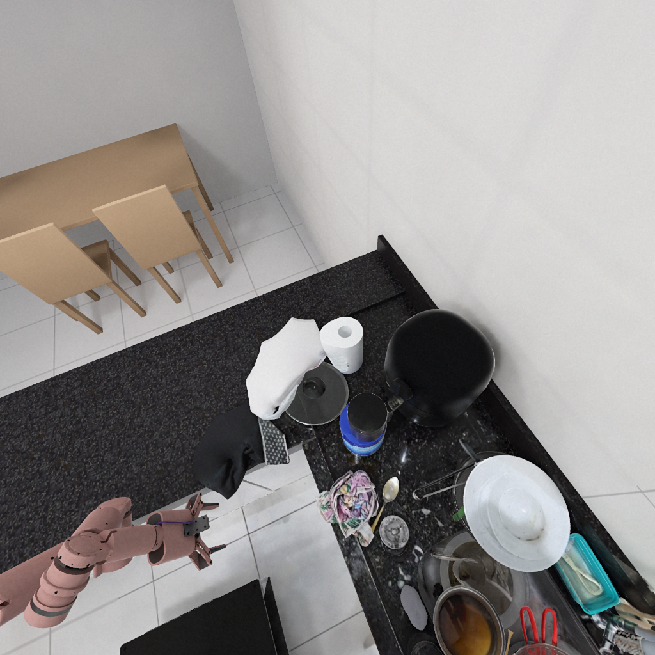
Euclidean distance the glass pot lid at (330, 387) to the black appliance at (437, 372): 40cm
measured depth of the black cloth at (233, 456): 100cm
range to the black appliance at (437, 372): 78cm
